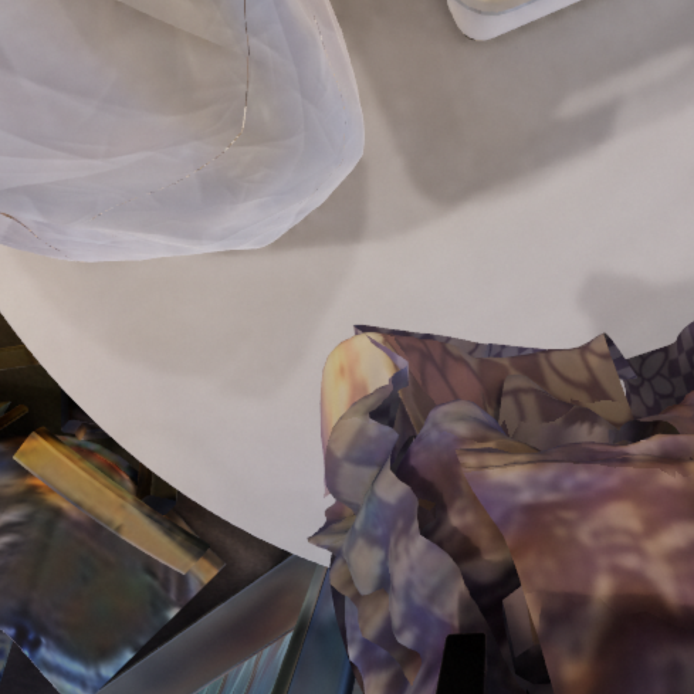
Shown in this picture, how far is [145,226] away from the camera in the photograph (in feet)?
0.78

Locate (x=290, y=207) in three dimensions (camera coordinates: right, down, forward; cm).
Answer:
(-2.1, -7.5, 29.6)

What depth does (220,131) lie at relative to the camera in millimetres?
182

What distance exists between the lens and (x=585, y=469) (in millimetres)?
71

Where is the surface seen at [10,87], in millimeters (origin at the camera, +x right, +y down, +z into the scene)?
(-62, -52, 128)

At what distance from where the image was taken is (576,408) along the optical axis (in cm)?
11.2

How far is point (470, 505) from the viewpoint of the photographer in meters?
0.10

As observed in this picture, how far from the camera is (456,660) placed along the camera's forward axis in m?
0.08

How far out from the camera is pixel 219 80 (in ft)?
0.55

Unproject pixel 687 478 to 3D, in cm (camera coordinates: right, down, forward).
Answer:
(5.5, 2.2, 6.8)

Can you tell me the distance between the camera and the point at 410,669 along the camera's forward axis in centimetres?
10.5

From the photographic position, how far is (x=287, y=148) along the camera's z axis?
8.89 inches
